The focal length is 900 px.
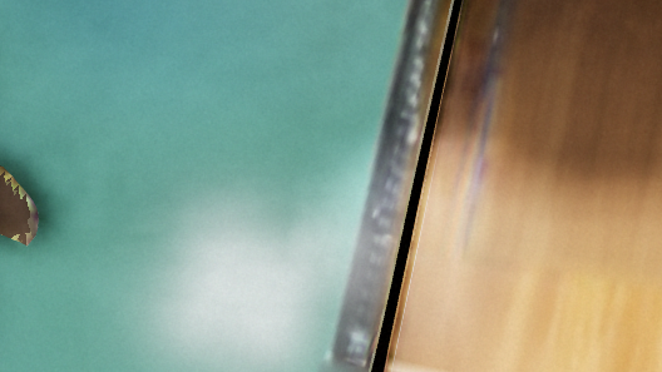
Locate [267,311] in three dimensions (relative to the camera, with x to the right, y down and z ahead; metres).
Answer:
(-0.013, 0.027, 0.191)

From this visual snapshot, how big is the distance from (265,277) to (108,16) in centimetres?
6.6

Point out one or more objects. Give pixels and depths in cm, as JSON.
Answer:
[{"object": "dark brown scrap", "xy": [5, 198], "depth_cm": 19.1}]

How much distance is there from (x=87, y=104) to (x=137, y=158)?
1.6 centimetres

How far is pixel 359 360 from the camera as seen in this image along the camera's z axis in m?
0.189

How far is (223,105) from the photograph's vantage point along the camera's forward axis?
0.632 ft

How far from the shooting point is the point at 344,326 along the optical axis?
189 mm

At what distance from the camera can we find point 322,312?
0.623ft

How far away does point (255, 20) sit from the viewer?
0.193m

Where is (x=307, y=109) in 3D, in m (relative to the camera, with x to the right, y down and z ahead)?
(-0.005, -0.016, 0.191)

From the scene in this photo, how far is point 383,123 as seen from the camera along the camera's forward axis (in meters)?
0.190

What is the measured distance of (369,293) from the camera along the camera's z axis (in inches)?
7.45

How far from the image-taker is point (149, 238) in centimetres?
19.3

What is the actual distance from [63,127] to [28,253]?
0.094ft
